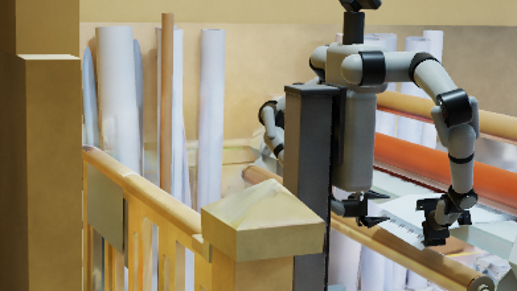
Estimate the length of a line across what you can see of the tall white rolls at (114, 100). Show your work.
True size: about 15.2 cm
Endpoints: (99, 101), (136, 99)
Size in the image = sqrt((136 - 99)^2 + (101 - 99)^2) = 37 px
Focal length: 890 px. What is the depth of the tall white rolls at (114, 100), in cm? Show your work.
Depth = focal length * true size / size in the image = 890 * 15.2 / 37 = 365.6 cm
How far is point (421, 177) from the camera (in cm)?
302.7
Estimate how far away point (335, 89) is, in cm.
245.6
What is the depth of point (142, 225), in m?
3.125
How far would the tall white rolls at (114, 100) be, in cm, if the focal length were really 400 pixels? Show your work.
Depth = focal length * true size / size in the image = 400 * 15.2 / 37 = 164.3 cm
